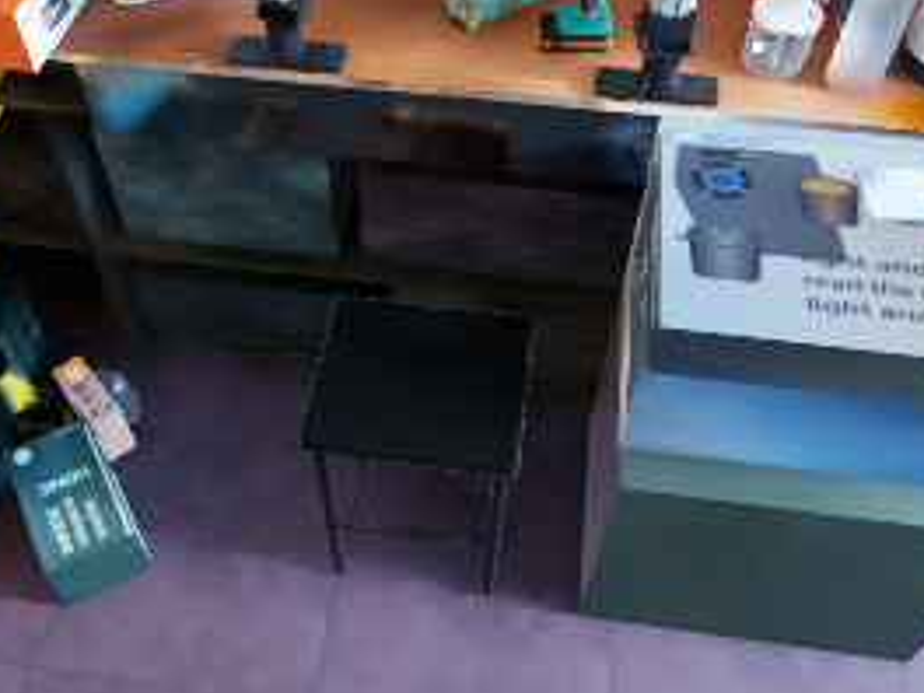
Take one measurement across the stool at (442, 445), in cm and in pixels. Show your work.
Real span ≈ 39.1 cm
Edge pixels: (301, 425), (521, 457)
Apparent span = √((521 − 301)² + (457 − 425)²) = 222 px
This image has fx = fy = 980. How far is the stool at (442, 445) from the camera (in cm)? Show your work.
Depth = focal length × real span / apparent span = 980 × 39.1 / 222 = 172.6 cm
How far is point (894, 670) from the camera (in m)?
2.034
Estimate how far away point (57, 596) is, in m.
2.157
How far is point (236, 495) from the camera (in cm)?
230.4
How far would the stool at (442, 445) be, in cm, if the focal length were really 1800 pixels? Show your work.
Depth = focal length × real span / apparent span = 1800 × 39.1 / 222 = 317.0 cm
